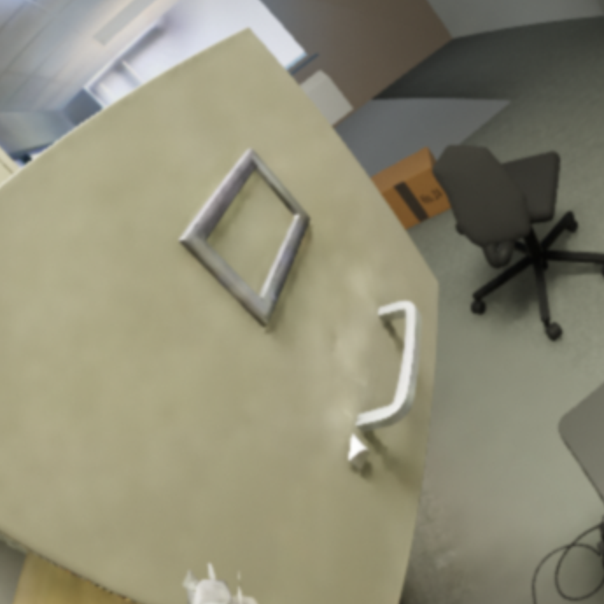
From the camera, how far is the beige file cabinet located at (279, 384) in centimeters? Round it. 20
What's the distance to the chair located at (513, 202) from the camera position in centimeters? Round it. 123
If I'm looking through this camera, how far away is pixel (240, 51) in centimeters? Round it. 27
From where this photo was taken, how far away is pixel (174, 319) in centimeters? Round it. 16
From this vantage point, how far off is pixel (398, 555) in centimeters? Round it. 24
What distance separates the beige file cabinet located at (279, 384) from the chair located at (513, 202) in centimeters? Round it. 129
